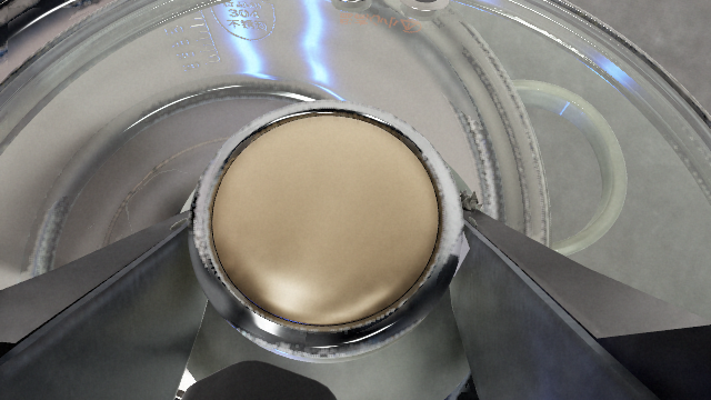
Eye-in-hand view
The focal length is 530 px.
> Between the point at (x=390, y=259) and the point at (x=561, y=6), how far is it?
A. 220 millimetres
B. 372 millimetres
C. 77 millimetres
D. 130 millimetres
D.
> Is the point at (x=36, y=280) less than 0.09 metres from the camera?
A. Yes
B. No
A.
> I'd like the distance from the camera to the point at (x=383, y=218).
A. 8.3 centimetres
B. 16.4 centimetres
A.
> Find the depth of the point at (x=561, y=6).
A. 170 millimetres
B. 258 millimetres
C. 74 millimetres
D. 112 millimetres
A.
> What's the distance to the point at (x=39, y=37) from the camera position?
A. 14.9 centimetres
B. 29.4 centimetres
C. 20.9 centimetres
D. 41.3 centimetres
C.
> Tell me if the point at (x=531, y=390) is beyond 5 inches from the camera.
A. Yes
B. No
B.
